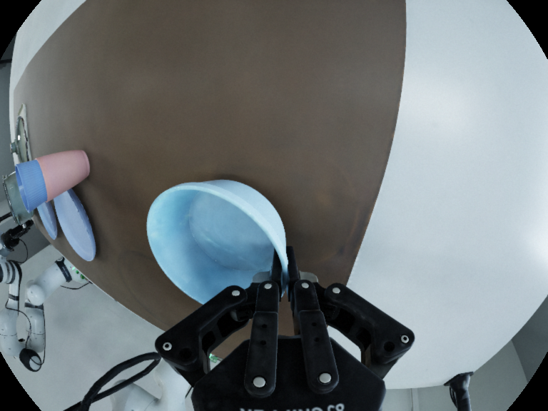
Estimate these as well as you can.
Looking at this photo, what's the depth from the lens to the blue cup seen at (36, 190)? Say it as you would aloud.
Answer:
Eighteen centimetres
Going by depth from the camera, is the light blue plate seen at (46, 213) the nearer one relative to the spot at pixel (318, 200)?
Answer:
No
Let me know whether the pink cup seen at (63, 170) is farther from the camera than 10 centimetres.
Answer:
Yes
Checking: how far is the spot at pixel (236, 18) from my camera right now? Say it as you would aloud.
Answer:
Fifteen centimetres
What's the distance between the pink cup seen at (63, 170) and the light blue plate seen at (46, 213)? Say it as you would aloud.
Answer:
Fifty-nine centimetres
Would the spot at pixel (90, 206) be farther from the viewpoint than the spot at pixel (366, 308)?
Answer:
Yes
